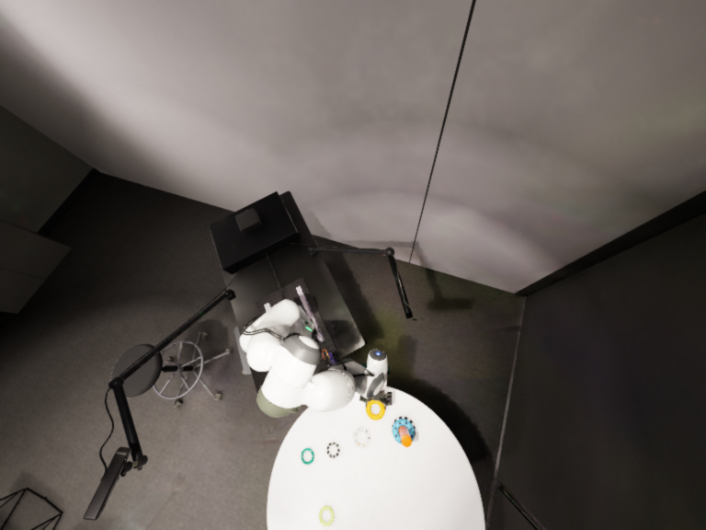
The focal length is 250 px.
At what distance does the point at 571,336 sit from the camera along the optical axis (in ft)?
5.040

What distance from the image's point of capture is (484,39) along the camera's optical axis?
2.531ft

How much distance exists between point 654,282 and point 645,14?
106.6 centimetres

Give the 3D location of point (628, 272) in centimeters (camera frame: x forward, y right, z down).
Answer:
(127.3, 140.9, 4.0)

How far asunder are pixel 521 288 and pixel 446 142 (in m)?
1.653

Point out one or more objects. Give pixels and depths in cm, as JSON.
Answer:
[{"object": "stool", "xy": [145, 374], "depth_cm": 173.8}]

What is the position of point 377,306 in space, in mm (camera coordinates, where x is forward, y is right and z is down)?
(2424, 237, 408)

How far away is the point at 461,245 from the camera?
74.49 inches

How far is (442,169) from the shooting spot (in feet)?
4.256

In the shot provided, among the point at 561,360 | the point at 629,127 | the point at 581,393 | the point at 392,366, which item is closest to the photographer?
the point at 629,127

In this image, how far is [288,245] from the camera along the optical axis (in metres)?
1.550

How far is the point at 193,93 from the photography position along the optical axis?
1453mm

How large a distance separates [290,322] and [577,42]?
1.233 meters

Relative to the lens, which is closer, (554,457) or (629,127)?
(629,127)

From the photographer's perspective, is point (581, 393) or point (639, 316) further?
point (581, 393)

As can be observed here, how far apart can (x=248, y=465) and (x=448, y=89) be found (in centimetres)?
287.2

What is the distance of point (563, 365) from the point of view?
151.9 cm

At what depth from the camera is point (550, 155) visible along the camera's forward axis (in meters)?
1.024
